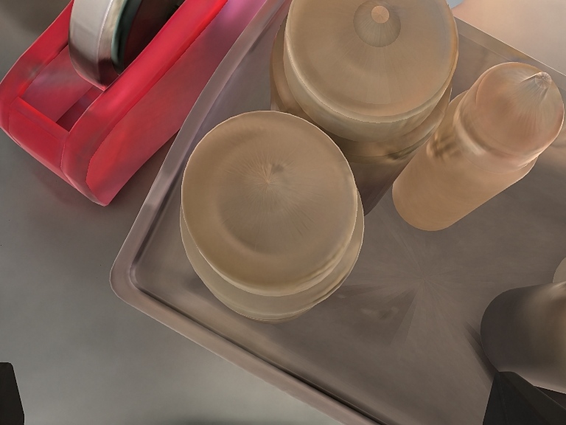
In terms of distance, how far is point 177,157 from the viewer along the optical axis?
25.0cm

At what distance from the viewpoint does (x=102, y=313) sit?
0.363 m

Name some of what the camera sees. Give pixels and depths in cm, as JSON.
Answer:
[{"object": "small squeeze bottle", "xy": [443, 178], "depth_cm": 27.9}, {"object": "large beige squeeze bottle", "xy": [281, 237], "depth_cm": 18.6}]

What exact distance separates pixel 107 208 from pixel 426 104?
22.7cm

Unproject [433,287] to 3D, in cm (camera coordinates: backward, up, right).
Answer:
(-36.4, -4.2, 8.5)

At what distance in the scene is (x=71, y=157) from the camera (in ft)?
1.035

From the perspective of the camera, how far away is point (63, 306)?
364 mm

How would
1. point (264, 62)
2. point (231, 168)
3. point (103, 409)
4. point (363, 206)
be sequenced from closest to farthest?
point (231, 168)
point (264, 62)
point (363, 206)
point (103, 409)

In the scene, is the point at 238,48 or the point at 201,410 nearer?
the point at 238,48

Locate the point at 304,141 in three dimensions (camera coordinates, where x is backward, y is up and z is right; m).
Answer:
(-0.193, 0.021, 0.006)

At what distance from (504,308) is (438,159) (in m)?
0.100

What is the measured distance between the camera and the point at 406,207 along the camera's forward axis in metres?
0.348

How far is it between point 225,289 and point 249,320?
0.149 meters

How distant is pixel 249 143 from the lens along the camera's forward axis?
7.54 inches

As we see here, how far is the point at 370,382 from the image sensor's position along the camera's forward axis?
1.156ft

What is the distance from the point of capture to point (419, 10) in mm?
204

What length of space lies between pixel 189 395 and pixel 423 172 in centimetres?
17.7

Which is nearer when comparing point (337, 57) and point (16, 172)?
point (337, 57)
